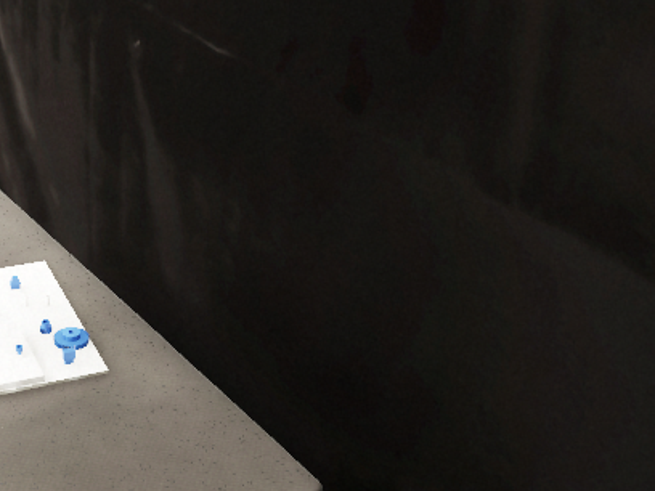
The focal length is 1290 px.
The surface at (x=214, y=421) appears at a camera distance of 2.08 m.
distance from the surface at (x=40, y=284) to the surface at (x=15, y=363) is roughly 0.28 m
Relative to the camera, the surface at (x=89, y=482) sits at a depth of 1.92 m.
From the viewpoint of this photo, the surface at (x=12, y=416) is 2.04 m away.
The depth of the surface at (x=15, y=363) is 2.13 m.
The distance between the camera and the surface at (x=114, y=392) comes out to 2.12 m.
